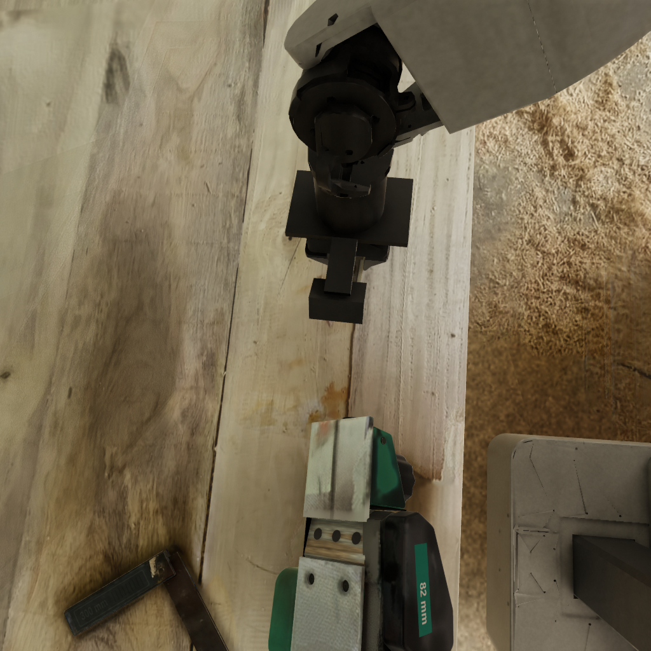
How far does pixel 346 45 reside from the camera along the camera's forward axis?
0.26m

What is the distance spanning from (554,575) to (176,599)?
2.635ft

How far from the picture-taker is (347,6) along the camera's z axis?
239 millimetres

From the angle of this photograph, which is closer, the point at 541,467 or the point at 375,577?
the point at 375,577

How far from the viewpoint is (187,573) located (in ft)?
1.66

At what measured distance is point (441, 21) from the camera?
0.22m

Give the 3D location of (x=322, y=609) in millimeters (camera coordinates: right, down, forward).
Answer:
(-2, 231, 387)

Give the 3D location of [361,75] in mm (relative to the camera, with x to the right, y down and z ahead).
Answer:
(20, -138, 262)

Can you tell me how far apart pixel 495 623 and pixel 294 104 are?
117.6 centimetres

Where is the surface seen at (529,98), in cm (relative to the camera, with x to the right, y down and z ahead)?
(10.8, -12.0, 25.2)

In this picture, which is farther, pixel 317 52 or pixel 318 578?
pixel 318 578

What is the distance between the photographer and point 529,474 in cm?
100.2

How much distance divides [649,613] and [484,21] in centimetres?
85.6

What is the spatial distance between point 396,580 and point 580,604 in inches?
32.92

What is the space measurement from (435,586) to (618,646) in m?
0.85

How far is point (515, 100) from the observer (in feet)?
0.83

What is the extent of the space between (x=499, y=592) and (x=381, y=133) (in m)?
1.08

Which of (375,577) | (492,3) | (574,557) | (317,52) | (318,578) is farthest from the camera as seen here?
(574,557)

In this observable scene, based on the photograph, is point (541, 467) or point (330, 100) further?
point (541, 467)

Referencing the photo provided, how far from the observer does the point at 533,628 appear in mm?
951

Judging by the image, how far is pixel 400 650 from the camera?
34.5 centimetres

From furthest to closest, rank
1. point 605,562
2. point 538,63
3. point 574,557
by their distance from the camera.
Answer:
point 574,557 → point 605,562 → point 538,63

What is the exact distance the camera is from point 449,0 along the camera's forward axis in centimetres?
21.1
